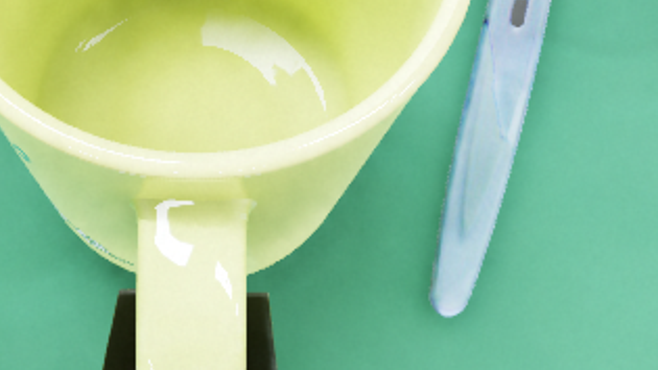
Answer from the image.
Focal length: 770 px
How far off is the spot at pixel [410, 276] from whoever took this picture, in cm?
approx. 21.7 centimetres

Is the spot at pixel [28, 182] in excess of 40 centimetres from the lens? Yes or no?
no

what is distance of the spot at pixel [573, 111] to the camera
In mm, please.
approx. 233 millimetres

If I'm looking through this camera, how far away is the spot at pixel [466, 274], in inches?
approx. 8.5 inches

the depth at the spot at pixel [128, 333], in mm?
approx. 131 millimetres

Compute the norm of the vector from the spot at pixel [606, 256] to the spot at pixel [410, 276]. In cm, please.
approx. 5.4 centimetres

